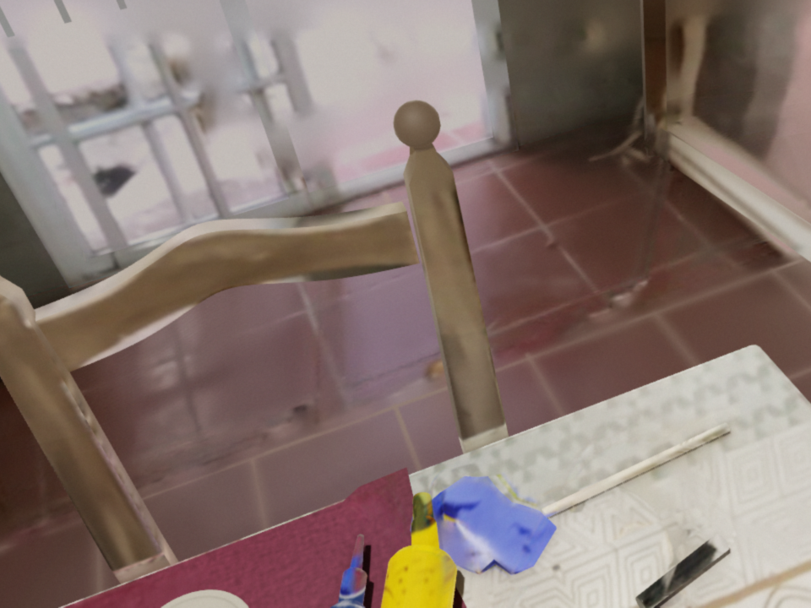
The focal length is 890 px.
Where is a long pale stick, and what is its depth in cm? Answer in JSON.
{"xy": [640, 467], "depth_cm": 89.0}
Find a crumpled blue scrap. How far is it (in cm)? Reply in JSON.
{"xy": [473, 523], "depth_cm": 84.8}
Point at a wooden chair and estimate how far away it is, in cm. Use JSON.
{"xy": [34, 365], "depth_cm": 79.4}
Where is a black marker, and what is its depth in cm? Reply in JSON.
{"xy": [666, 582], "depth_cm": 78.4}
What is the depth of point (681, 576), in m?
0.788
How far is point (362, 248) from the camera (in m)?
0.870
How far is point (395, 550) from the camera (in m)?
0.860
